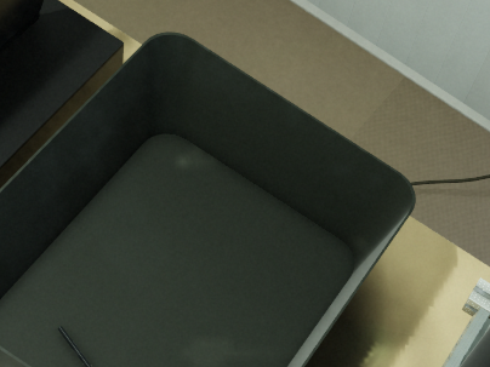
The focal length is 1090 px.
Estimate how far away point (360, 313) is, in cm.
140.8
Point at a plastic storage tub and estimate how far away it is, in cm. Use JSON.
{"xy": [265, 213], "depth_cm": 143.0}
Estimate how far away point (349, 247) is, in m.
1.437
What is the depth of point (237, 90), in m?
1.341
